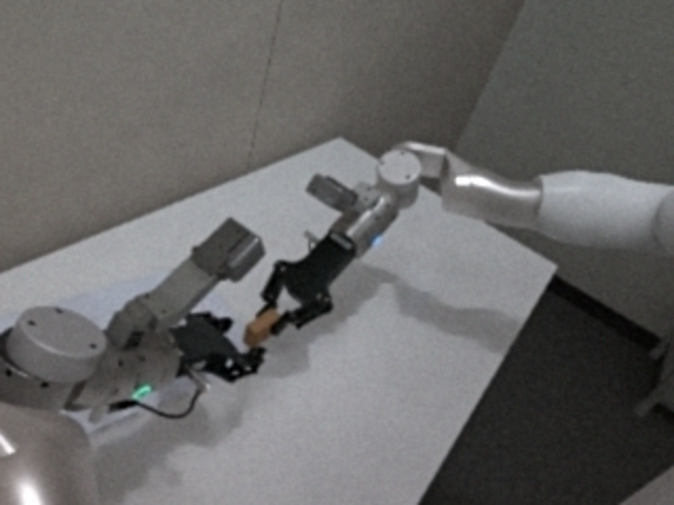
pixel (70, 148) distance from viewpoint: 652 mm
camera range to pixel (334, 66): 1096 mm
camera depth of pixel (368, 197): 617 mm
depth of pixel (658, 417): 1939 mm
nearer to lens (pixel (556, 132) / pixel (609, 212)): Pixel (609, 212)
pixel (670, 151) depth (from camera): 1922 mm
